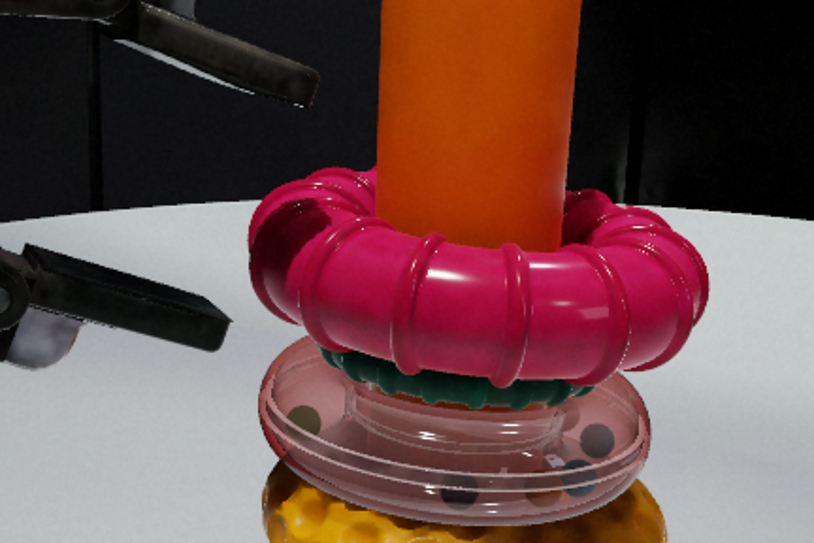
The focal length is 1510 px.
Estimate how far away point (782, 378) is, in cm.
63.0
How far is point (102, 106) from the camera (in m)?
2.161
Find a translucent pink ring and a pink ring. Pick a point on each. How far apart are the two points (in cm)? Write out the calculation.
Translucent pink ring: pixel (470, 468), depth ≈ 28.3 cm
Pink ring: pixel (537, 321), depth ≈ 27.2 cm
Offset in the image plane ≈ 3.0 cm
Depth offset = 28.3 − 27.2 = 1.1 cm
Distance = √(offset in the image plane² + depth offset²) = √(3.0² + 1.1²) = 3.2 cm
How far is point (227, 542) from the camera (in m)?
0.443
